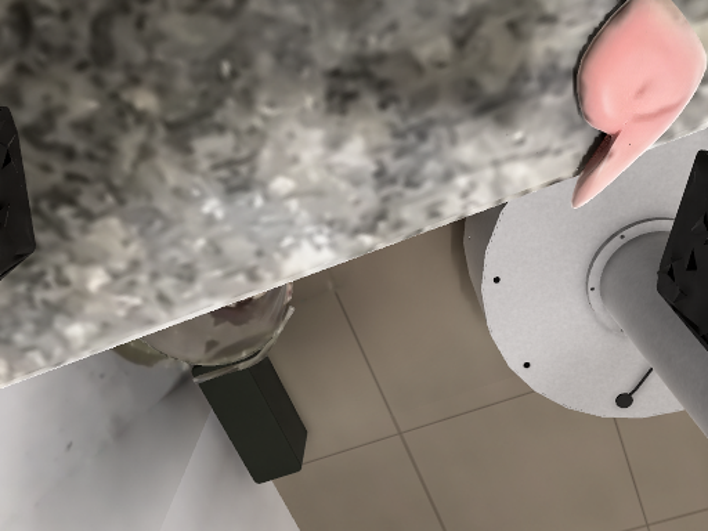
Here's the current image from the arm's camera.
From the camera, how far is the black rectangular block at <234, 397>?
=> Approx. 48.3 inches
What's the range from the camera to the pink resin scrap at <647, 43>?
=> Approx. 5.4 inches
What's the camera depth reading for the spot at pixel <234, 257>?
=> Approx. 6.6 inches
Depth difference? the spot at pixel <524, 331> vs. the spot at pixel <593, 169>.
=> Approx. 33.1 inches
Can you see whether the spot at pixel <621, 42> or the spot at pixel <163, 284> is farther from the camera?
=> The spot at pixel <163, 284>
